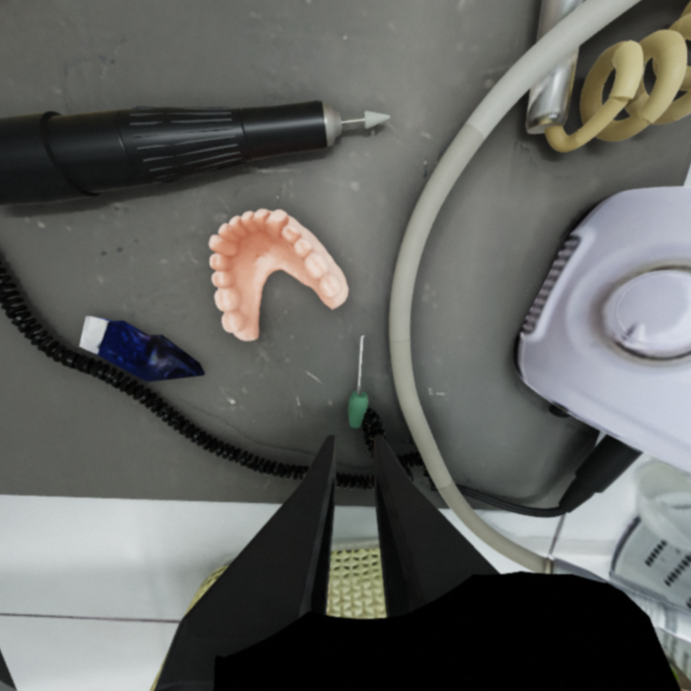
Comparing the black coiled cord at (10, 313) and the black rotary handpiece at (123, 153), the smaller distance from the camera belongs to the black rotary handpiece.
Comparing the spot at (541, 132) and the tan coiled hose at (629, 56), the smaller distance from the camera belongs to the tan coiled hose at (629, 56).
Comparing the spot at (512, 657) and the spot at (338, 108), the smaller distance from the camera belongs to the spot at (512, 657).
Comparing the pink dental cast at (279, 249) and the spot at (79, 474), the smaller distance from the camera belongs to the pink dental cast at (279, 249).
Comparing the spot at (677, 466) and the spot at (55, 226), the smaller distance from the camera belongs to the spot at (677, 466).
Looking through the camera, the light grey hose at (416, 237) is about 5.4 in away.
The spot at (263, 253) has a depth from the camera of 5.9 in.
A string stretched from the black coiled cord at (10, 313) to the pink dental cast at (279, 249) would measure 5.2 in.
